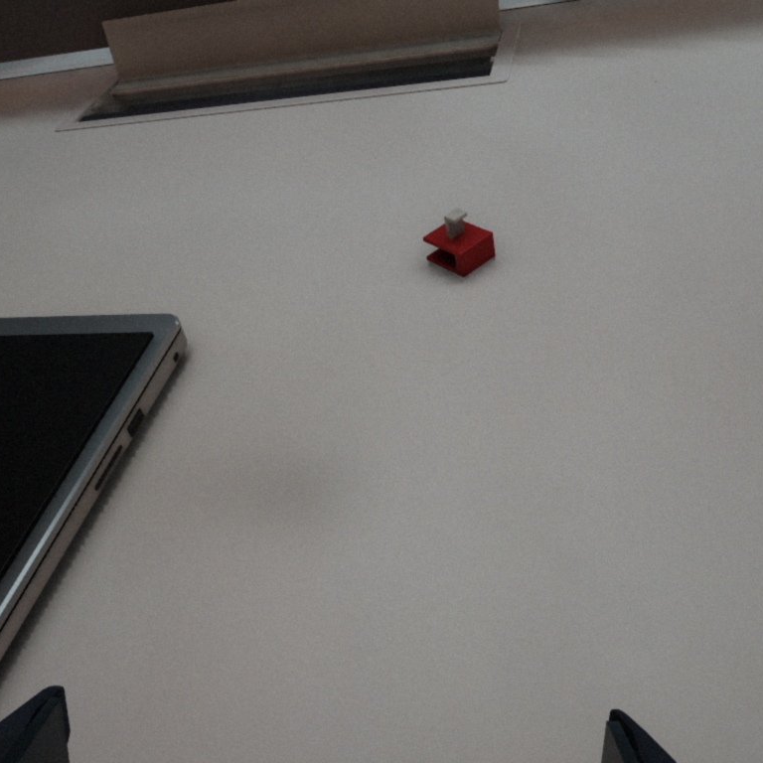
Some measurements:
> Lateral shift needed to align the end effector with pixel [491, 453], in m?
Right by 0.044 m
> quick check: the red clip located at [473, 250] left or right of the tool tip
Right
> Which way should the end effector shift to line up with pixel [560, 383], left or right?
Right
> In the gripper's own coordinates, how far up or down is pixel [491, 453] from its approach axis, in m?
Down by 0.055 m
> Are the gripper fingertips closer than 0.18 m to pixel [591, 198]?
No
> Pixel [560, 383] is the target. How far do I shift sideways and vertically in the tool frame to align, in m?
Right by 0.075 m, down by 0.036 m
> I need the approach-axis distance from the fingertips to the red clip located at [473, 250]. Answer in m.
About 0.324 m
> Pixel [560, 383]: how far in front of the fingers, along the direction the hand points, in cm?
About 24.0 cm
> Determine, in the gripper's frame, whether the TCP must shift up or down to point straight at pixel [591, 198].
Up
